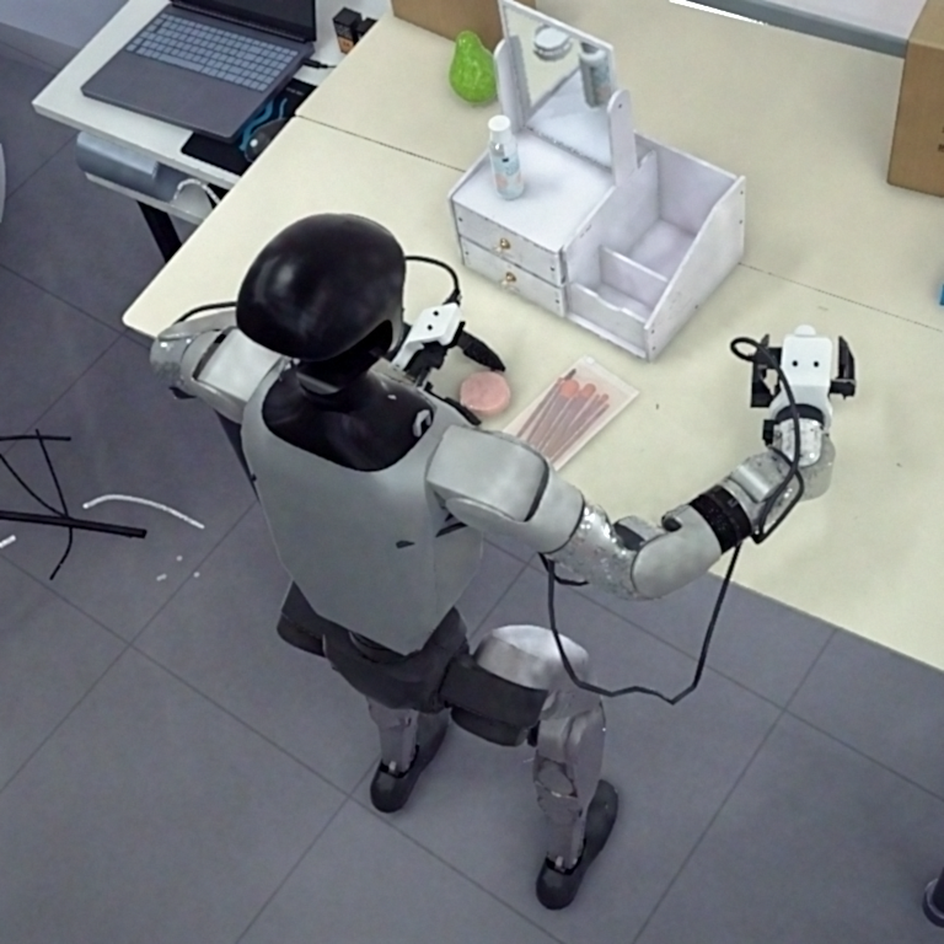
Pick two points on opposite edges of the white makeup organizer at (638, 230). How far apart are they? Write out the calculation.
Actual size ≈ 25.6 cm
Opposite edges: (533, 302), (631, 106)
Apparent size = √((631 - 533)² + (302 - 106)²) = 219 px
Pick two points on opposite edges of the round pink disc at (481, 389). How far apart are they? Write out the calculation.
Actual size ≈ 5.6 cm
Opposite edges: (469, 377), (502, 410)
Apparent size = √((502 - 469)² + (410 - 377)²) = 47 px
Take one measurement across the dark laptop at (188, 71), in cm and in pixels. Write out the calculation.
Actual size ≈ 32.8 cm
Opposite edges: (95, 71), (297, 71)
Apparent size = 297 - 95 = 202 px
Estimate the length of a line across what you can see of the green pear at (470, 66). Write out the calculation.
Actual size ≈ 9.0 cm
Opposite edges: (466, 30), (475, 103)
Apparent size = √((475 - 466)² + (103 - 30)²) = 74 px
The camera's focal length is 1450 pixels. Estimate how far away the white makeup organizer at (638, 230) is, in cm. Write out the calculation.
Depth = focal length × actual size / apparent size = 1450 × 25.6 / 219 = 169.5 cm
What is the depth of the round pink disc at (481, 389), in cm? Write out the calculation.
Depth = focal length × actual size / apparent size = 1450 × 5.6 / 47 = 172.8 cm
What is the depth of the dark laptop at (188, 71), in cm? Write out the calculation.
Depth = focal length × actual size / apparent size = 1450 × 32.8 / 202 = 235.4 cm
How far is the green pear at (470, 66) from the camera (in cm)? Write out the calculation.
Depth = focal length × actual size / apparent size = 1450 × 9.0 / 74 = 176.4 cm
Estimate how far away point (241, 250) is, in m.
1.82
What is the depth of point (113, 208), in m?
3.01
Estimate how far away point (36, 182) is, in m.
3.08
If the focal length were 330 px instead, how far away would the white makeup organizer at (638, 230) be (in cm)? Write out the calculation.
Depth = focal length × actual size / apparent size = 330 × 25.6 / 219 = 38.6 cm
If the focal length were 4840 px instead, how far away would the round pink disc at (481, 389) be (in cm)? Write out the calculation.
Depth = focal length × actual size / apparent size = 4840 × 5.6 / 47 = 576.7 cm
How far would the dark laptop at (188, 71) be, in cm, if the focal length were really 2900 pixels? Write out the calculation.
Depth = focal length × actual size / apparent size = 2900 × 32.8 / 202 = 470.9 cm
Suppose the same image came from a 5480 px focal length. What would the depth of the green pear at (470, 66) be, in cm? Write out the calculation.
Depth = focal length × actual size / apparent size = 5480 × 9.0 / 74 = 666.5 cm
